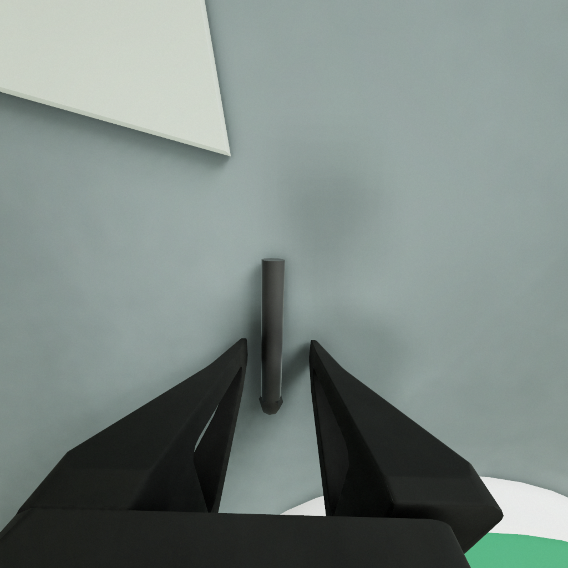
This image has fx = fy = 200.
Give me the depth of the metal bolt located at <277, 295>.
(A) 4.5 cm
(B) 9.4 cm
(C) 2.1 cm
(B) 9.4 cm
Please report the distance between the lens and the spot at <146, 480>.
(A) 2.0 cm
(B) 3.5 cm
(B) 3.5 cm
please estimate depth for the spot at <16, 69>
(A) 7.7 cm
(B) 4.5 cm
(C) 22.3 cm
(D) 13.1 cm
(A) 7.7 cm
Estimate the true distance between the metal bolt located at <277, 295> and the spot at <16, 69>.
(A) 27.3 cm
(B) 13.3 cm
(B) 13.3 cm
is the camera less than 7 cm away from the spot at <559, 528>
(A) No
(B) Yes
(A) No
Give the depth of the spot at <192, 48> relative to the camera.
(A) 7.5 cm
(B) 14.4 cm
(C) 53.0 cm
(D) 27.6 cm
(A) 7.5 cm
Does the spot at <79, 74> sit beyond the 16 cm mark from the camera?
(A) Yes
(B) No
(B) No
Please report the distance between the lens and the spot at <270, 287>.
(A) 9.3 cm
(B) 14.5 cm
(A) 9.3 cm
